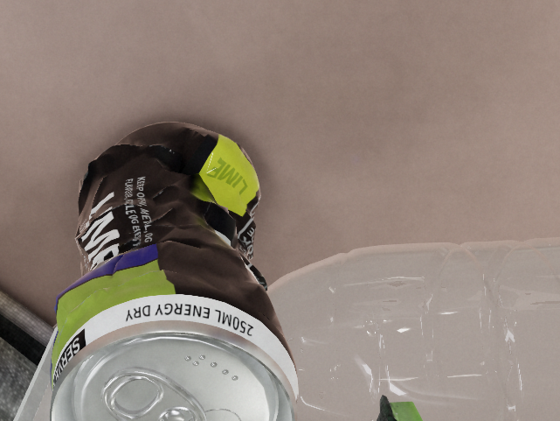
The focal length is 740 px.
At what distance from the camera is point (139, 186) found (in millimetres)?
220

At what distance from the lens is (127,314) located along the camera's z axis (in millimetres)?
153

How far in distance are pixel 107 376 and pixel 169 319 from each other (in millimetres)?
21

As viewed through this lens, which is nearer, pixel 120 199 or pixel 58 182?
pixel 120 199

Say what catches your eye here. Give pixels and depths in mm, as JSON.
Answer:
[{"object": "black crushed can", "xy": [204, 359], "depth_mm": 157}]

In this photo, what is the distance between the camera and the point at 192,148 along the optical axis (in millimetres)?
239

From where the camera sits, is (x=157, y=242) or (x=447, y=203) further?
(x=447, y=203)

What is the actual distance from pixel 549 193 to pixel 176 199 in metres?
0.16

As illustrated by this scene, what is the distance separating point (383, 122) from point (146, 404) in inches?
6.11

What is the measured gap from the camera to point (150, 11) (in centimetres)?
25.3

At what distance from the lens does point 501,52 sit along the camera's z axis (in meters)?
0.28

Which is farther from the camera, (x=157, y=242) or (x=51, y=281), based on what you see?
(x=51, y=281)

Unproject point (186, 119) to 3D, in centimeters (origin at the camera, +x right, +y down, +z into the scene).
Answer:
(-3.4, -3.3, 26.9)

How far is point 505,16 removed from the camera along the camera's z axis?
0.27 m

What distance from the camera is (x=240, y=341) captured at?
151 mm

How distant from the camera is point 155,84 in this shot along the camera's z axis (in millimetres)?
262

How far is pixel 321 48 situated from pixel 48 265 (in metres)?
0.13

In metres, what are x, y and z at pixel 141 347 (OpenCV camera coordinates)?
(-0.029, 0.029, 0.154)
